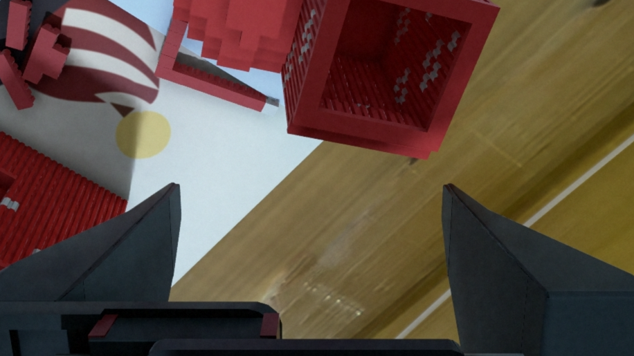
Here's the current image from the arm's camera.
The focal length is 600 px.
the short red bar at (14, 36) or point (425, 99) farther away ... the short red bar at (14, 36)
camera depth of point (26, 272) ... 119 millimetres
point (529, 238) depth from viewpoint ... 135 millimetres
estimated depth of point (493, 294) ... 136 millimetres
dist the short red bar at (14, 36) to point (221, 14) ... 103 millimetres
